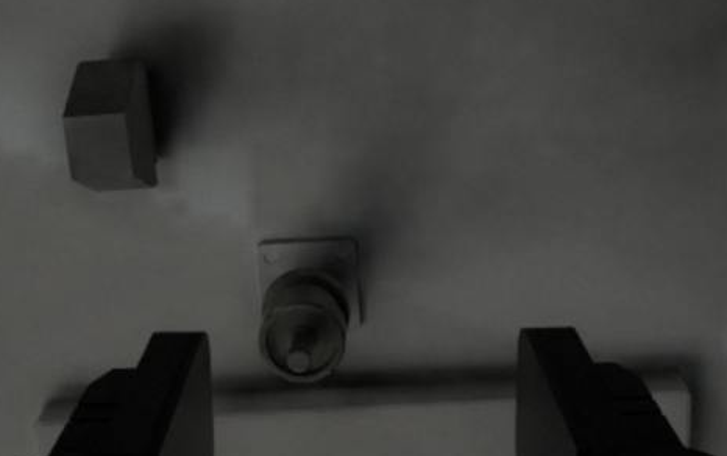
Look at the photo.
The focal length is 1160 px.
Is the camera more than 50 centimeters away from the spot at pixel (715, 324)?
no
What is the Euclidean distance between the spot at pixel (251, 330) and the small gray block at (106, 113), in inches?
2.2 inches
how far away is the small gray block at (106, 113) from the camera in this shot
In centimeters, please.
17.2 centimeters
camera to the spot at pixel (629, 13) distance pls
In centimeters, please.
19.2 centimeters
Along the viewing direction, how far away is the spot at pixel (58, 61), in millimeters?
195 millimeters
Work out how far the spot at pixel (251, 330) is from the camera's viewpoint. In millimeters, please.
210 millimeters
